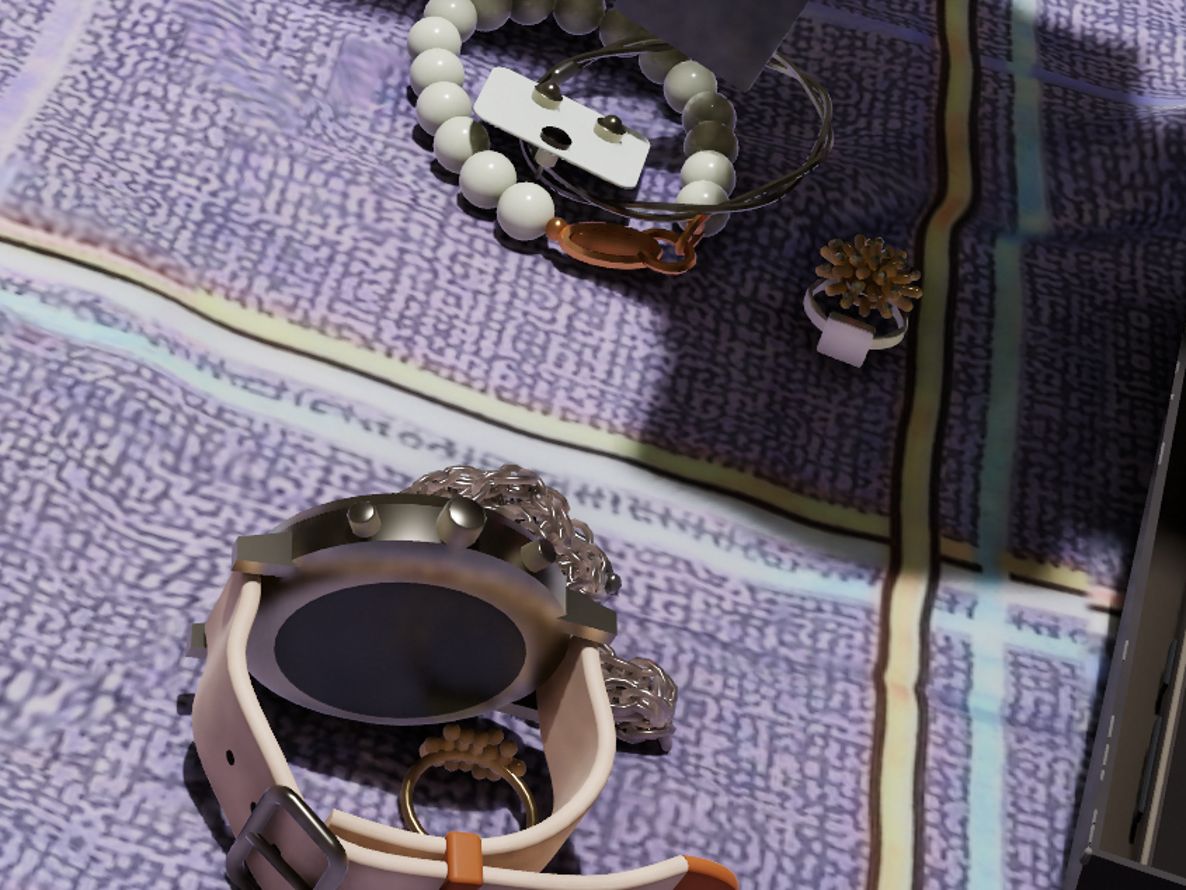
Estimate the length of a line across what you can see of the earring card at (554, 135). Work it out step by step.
Actual size ≈ 3.0 cm
Opposite edges: (479, 95), (638, 180)
Size in the image = √((638 − 479)² + (180 − 95)²) = 180 px
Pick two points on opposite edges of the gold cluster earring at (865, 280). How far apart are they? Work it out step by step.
Actual size ≈ 1.2 cm
Opposite edges: (851, 305), (886, 247)
Size in the image = √((886 − 851)² + (305 − 247)²) = 68 px
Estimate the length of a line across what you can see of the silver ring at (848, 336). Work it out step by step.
Actual size ≈ 1.7 cm
Opposite edges: (804, 306), (896, 343)
Size in the image = √((896 − 804)² + (343 − 306)²) = 99 px
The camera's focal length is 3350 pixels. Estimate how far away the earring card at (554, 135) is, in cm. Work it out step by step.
Depth = focal length × actual size ÷ size in the image = 3350 × 3.0 ÷ 180 = 55.8 cm
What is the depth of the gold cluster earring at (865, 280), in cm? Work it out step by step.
Depth = focal length × actual size ÷ size in the image = 3350 × 1.2 ÷ 68 = 59.1 cm
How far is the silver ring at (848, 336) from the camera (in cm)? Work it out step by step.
Depth = focal length × actual size ÷ size in the image = 3350 × 1.7 ÷ 99 = 57.5 cm
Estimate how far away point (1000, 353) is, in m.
0.568
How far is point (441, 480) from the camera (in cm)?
49.3
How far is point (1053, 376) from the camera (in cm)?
56.4
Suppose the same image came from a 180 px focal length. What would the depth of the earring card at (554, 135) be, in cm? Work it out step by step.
Depth = focal length × actual size ÷ size in the image = 180 × 3.0 ÷ 180 = 3.0 cm
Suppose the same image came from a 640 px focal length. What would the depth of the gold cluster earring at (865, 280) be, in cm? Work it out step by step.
Depth = focal length × actual size ÷ size in the image = 640 × 1.2 ÷ 68 = 11.3 cm
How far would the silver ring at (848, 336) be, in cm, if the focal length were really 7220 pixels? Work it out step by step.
Depth = focal length × actual size ÷ size in the image = 7220 × 1.7 ÷ 99 = 124.0 cm
